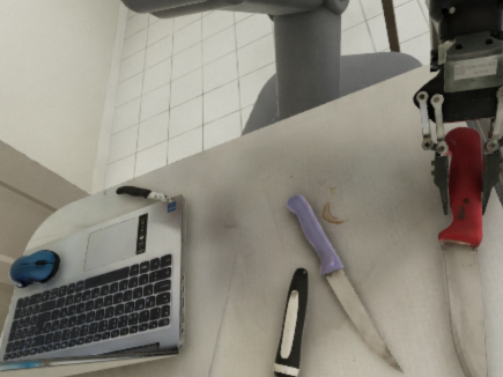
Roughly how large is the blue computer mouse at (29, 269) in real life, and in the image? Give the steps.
True size: about 8.9 cm
Endpoints: (9, 276), (59, 261)
Size in the image = sqrt((59 - 9)^2 + (276 - 261)^2) = 52 px
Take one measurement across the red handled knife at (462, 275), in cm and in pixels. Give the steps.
True size: about 24.7 cm
Endpoints: (458, 127), (465, 375)
Size in the image = sqrt((465 - 458)^2 + (375 - 127)^2) = 248 px
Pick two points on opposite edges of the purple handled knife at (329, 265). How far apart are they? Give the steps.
True size: about 21.8 cm
Endpoints: (291, 196), (385, 363)
Size in the image = sqrt((385 - 291)^2 + (363 - 196)^2) = 192 px
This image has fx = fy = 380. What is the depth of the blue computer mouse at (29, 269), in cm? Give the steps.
Depth = focal length * true size / size in the image = 380 * 8.9 / 52 = 65.0 cm
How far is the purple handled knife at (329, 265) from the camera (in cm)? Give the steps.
Depth = focal length * true size / size in the image = 380 * 21.8 / 192 = 43.1 cm
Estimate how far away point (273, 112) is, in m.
1.243
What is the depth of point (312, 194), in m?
0.492
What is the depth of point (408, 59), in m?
1.105
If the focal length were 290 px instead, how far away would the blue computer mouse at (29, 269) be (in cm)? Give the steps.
Depth = focal length * true size / size in the image = 290 * 8.9 / 52 = 49.6 cm
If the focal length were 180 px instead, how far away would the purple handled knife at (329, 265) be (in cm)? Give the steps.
Depth = focal length * true size / size in the image = 180 * 21.8 / 192 = 20.4 cm
